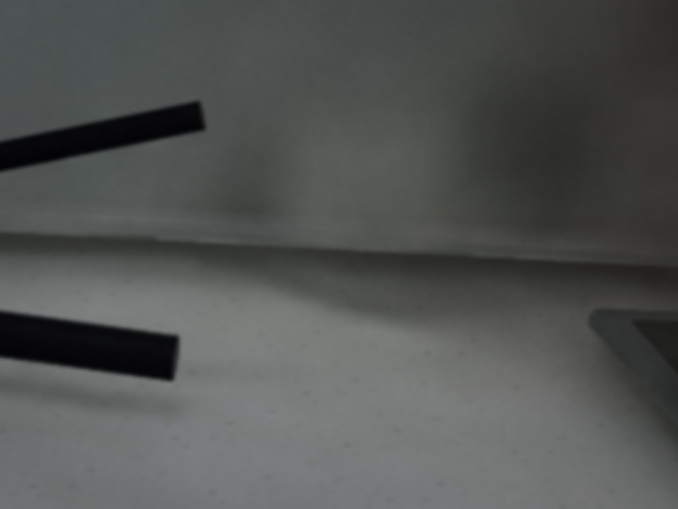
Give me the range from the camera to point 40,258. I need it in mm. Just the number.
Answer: 1123
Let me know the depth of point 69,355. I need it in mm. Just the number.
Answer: 1007
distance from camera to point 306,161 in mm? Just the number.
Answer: 1137
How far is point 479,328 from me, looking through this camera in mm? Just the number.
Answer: 1109
